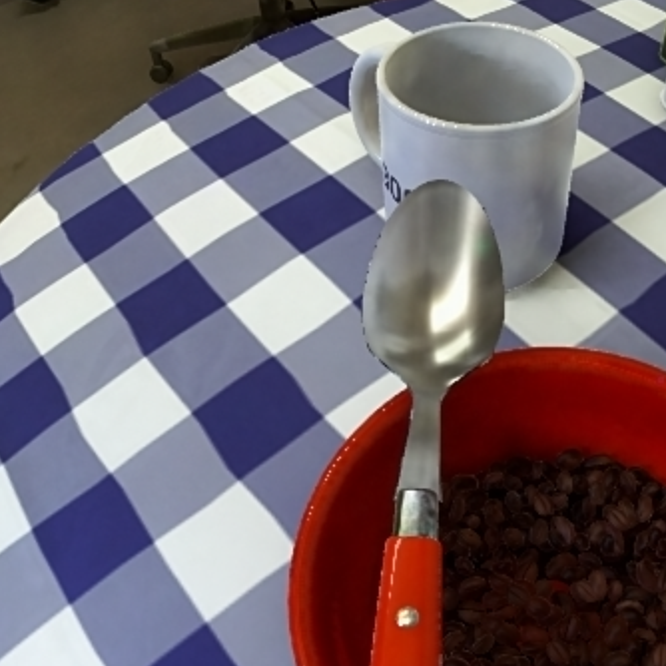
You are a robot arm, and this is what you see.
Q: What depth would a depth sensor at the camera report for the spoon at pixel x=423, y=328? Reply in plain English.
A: The spoon at pixel x=423, y=328 is at a depth of 207 millimeters.
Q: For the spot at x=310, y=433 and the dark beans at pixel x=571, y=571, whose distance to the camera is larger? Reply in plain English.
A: Of the spot at x=310, y=433 and the dark beans at pixel x=571, y=571, the one sitting further away is the spot at x=310, y=433.
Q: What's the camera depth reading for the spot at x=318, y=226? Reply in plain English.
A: The spot at x=318, y=226 has a depth from the camera of 361 millimeters.
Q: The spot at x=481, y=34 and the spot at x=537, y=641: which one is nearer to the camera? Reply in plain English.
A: In this photo, of the spot at x=481, y=34 and the spot at x=537, y=641, the one closer to the camera is the spot at x=537, y=641.
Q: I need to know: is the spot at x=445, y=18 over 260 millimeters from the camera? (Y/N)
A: Y.
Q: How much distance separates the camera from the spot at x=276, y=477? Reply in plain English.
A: The camera sees the spot at x=276, y=477 at a depth of 281 millimeters.
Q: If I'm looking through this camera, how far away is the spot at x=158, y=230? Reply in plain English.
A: The spot at x=158, y=230 appears at a camera distance of 377 millimeters.
